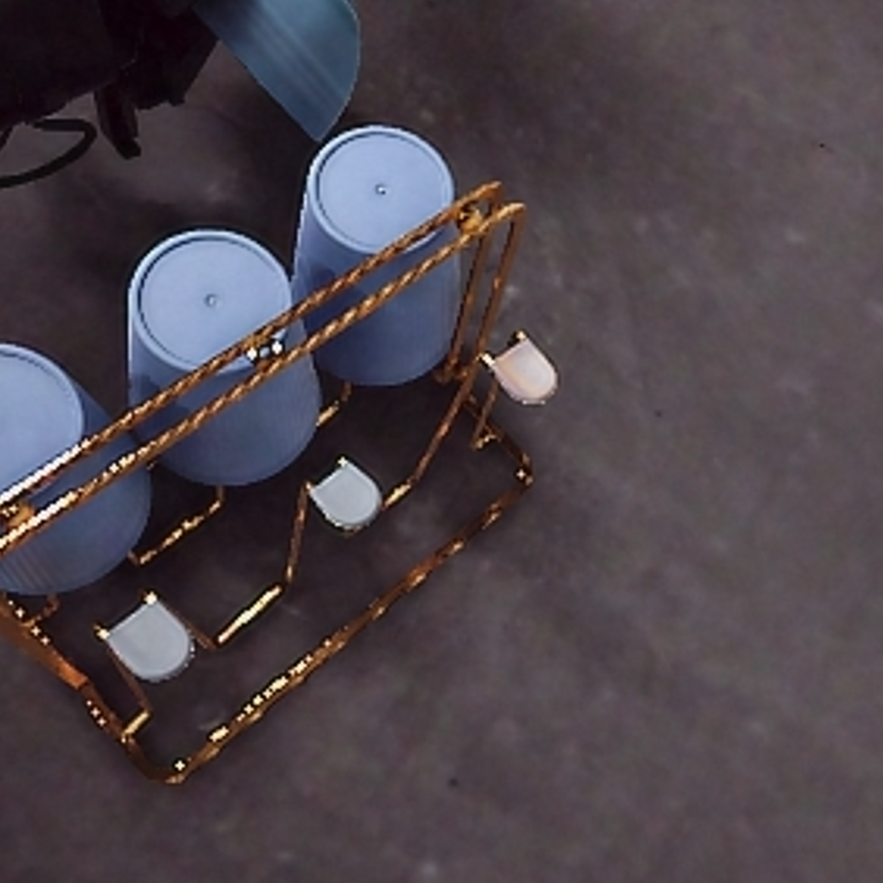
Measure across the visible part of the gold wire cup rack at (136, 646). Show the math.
Physical size ≈ 22.8 cm
Opposite edges: (47, 667), (532, 344)
Size in pixels = √((532 - 47)² + (667 - 344)²) = 583 px
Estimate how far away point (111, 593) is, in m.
0.45
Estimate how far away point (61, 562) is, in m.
0.38
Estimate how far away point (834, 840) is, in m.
0.49
